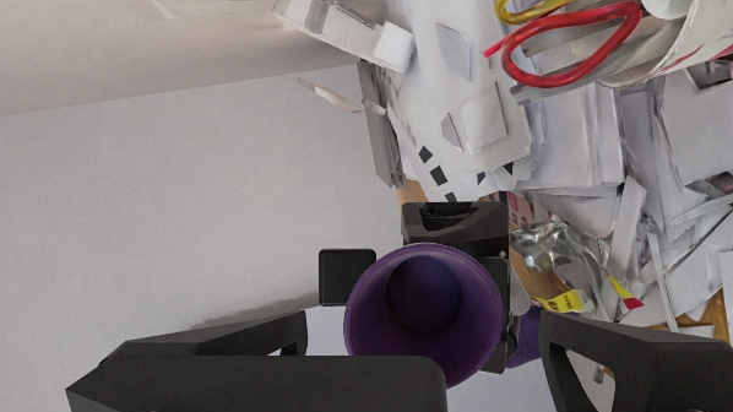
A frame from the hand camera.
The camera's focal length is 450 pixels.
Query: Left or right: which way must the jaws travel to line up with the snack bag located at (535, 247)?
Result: Right
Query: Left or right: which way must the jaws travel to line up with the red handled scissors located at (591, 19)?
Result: Right
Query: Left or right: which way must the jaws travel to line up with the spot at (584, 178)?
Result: Right
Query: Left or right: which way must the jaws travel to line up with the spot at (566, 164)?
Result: Right
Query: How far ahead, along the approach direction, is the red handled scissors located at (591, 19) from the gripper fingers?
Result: 18.7 cm
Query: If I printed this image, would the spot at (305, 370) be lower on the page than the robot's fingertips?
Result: Yep
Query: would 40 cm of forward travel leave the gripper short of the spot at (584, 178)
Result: Nope
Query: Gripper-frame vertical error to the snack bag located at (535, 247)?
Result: Down by 9.2 cm
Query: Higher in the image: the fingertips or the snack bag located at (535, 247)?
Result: The snack bag located at (535, 247)
